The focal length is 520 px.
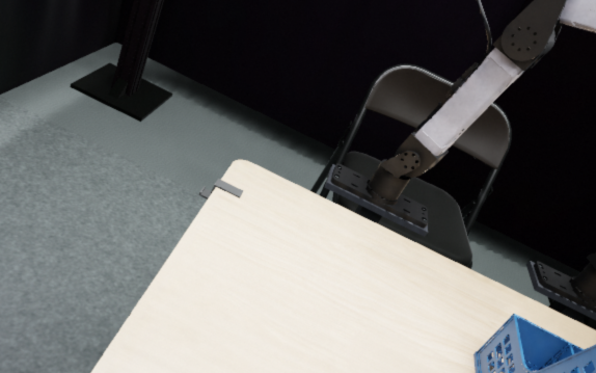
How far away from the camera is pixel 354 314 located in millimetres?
725

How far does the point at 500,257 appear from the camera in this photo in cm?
231.1

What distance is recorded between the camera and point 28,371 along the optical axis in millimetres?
1068

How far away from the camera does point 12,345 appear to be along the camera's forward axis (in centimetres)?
109.6

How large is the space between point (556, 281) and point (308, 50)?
4.329 ft

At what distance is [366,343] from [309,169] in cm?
156.0

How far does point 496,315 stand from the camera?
868 millimetres

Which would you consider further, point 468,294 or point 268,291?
point 468,294

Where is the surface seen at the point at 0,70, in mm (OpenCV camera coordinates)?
(-866, -339, 1496)

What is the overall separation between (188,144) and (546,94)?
4.381ft

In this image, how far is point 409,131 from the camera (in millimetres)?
2105

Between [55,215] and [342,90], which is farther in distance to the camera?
[342,90]

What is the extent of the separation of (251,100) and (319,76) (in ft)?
0.988

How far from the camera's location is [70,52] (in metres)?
1.834

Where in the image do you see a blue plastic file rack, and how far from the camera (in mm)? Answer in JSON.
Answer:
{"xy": [561, 365], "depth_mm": 571}

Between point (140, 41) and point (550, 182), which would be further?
point (550, 182)

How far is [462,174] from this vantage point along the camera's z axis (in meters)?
2.126

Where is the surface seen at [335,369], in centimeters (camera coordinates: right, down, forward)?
(4.5, 21.8, 63.4)
